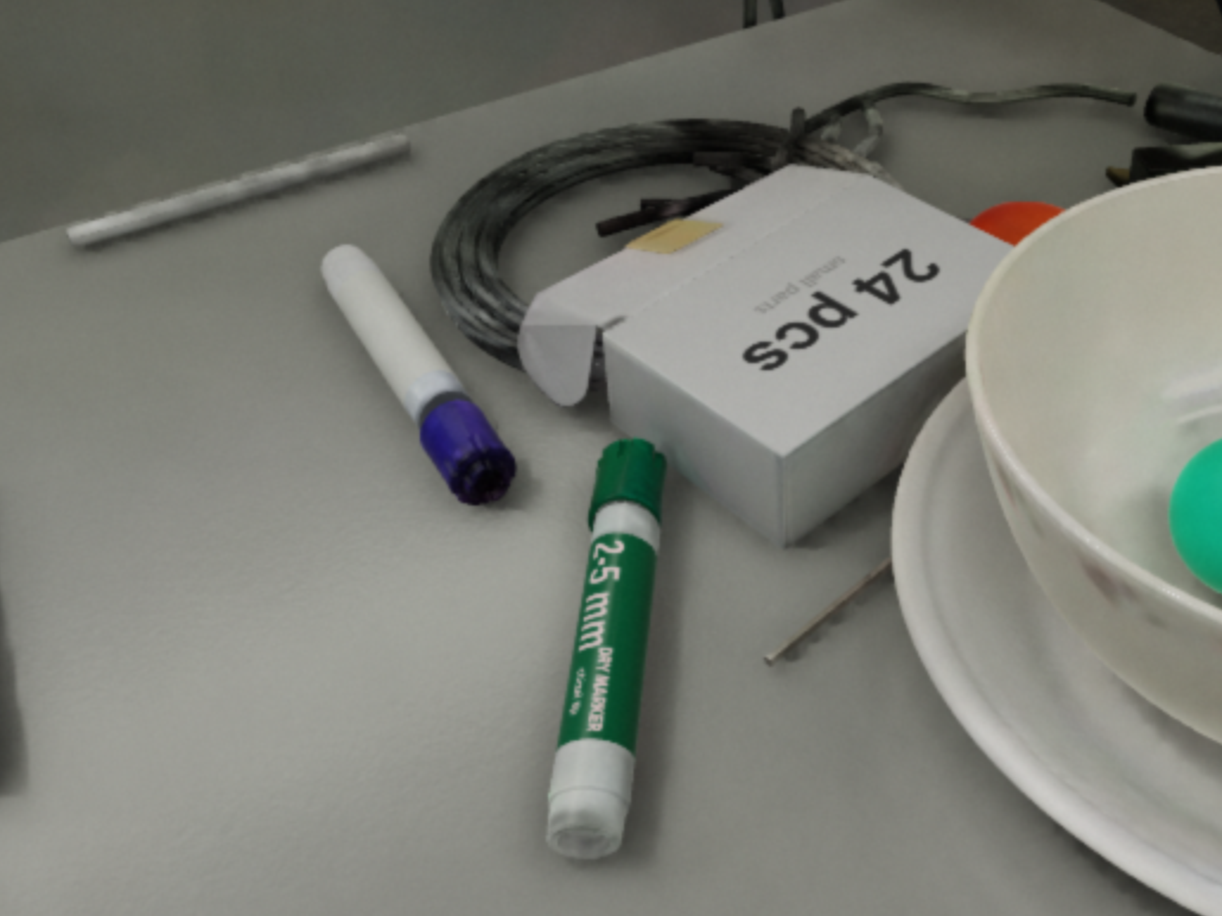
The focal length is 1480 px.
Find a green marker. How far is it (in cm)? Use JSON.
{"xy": [601, 630], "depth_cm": 33.9}
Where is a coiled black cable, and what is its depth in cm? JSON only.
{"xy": [577, 160], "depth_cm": 53.3}
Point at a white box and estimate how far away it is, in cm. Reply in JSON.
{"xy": [807, 309], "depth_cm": 41.3}
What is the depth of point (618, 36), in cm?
127.1
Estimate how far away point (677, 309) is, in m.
0.41
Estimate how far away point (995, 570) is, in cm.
36.0
